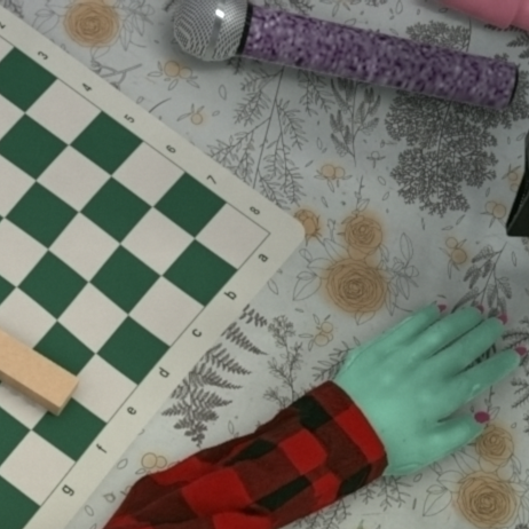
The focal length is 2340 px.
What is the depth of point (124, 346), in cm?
157.3
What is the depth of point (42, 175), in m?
1.616
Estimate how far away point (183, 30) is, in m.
1.629
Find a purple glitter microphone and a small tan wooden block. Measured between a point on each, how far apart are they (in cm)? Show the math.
Purple glitter microphone: pixel (291, 44), depth ≈ 162.9 cm
Small tan wooden block: pixel (37, 383), depth ≈ 154.2 cm
Offset across the image ≈ 29.8 cm
Depth offset = 162.9 − 154.2 = 8.7 cm
Total distance = √(offset across the image² + depth offset²) = √(29.8² + 8.7²) = 31.0 cm
